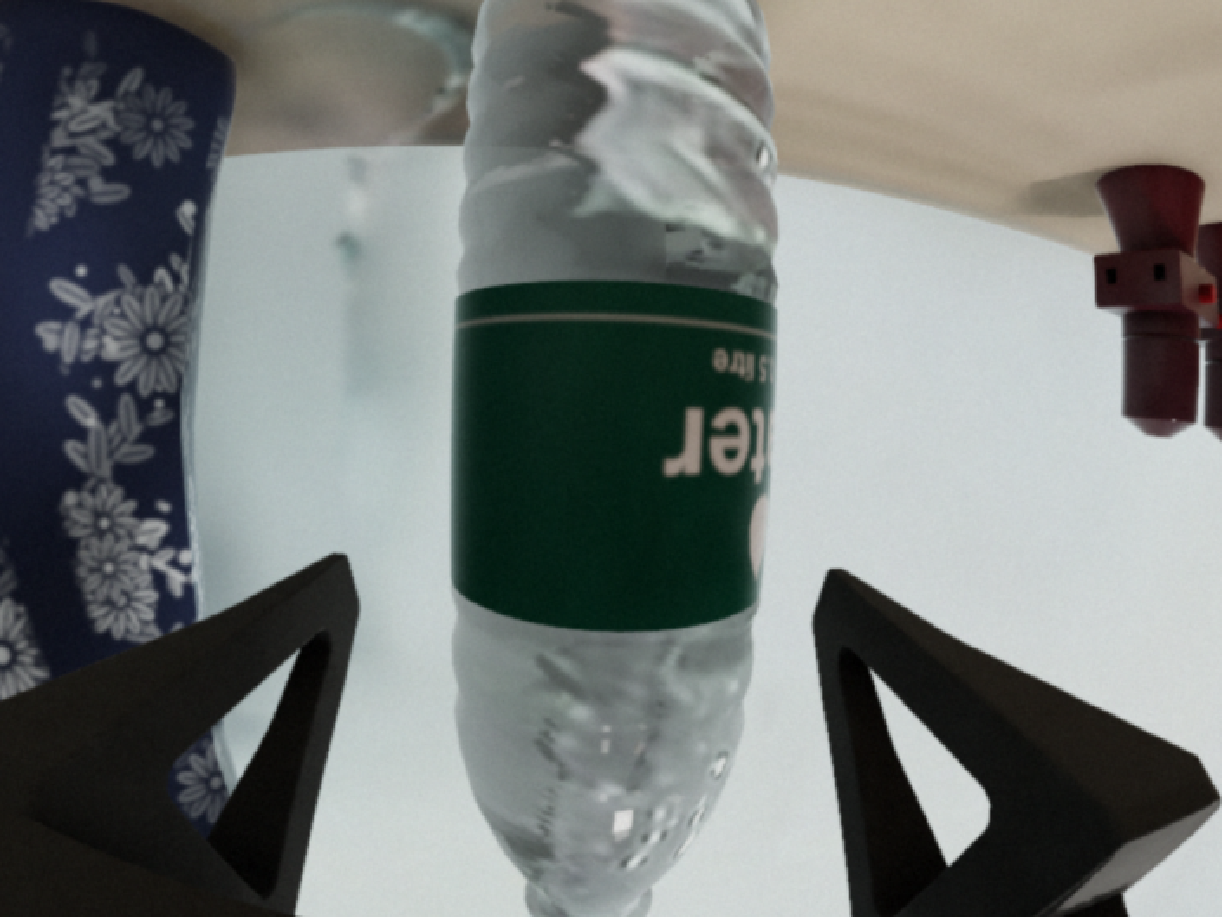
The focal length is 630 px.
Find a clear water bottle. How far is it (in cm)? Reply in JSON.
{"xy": [645, 205], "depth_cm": 8.8}
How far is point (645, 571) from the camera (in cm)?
9.3
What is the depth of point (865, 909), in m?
0.08
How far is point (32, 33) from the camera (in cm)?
7.2
